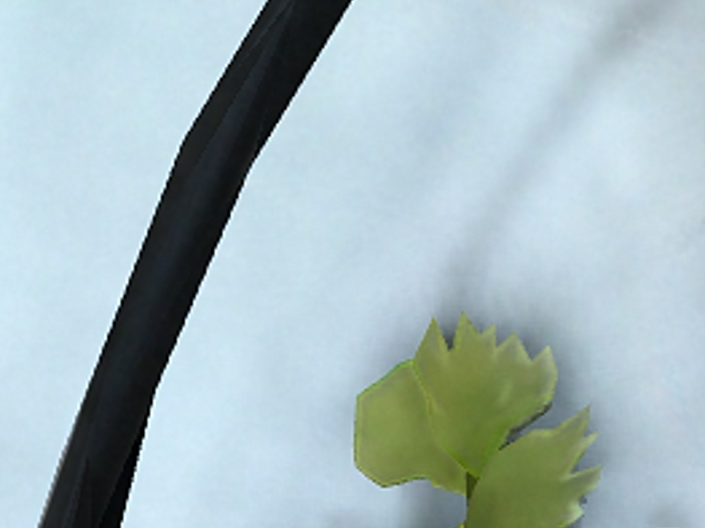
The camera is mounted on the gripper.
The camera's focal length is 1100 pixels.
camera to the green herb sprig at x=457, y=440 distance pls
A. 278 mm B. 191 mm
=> B
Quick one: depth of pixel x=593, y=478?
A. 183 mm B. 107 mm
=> A
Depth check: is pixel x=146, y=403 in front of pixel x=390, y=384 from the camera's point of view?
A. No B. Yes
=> B
